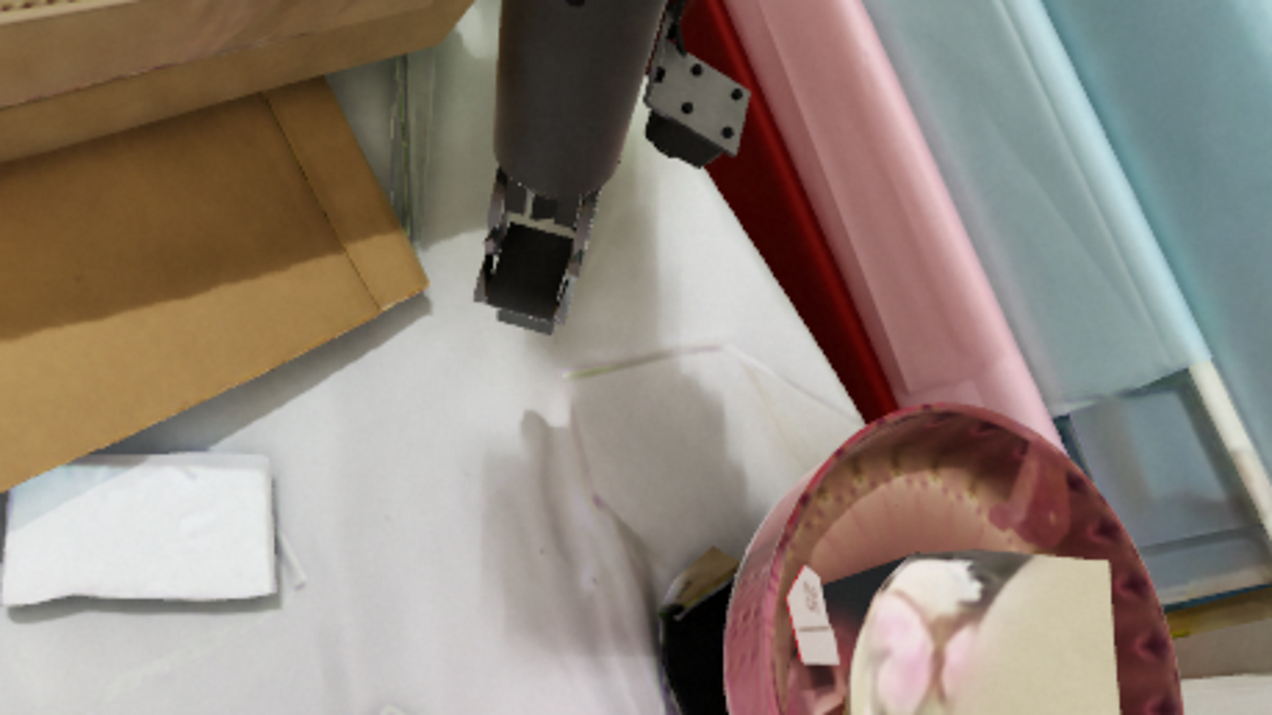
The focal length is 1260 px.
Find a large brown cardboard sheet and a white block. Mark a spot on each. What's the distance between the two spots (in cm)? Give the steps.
Large brown cardboard sheet: pixel (203, 236), depth ≈ 49.8 cm
White block: pixel (76, 505), depth ≈ 45.4 cm
Gap across the image ≈ 10.5 cm
Depth gap = 49.8 - 45.4 = 4.4 cm
Straight-line distance = √(gap across the image² + depth gap²) = √(10.5² + 4.4²) = 11.4 cm
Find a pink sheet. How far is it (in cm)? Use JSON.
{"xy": [879, 175], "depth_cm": 102.6}
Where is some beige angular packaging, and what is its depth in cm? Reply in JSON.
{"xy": [979, 658], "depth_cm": 38.3}
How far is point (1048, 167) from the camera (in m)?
0.896
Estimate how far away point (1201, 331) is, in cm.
83.4
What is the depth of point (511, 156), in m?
0.376
